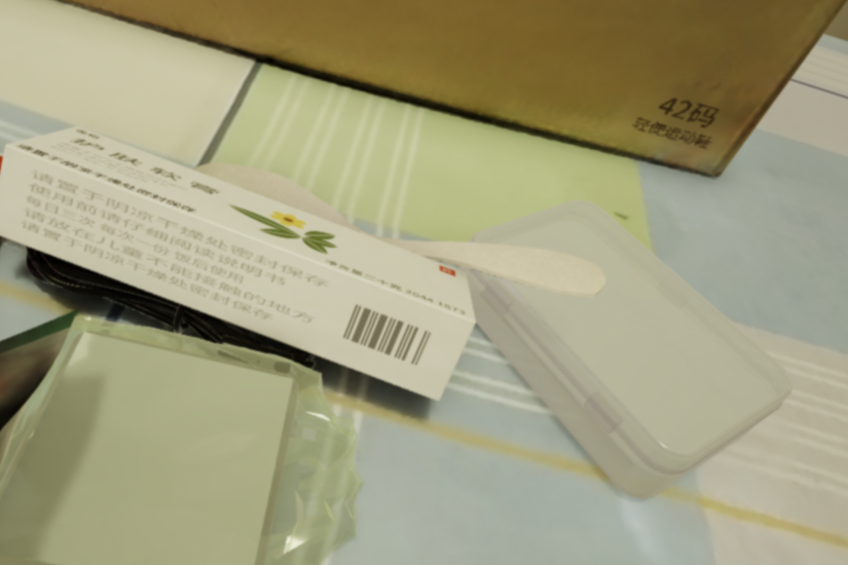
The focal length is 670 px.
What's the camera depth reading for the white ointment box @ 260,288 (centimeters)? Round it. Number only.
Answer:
17
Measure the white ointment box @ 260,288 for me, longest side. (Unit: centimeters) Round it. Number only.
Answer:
13
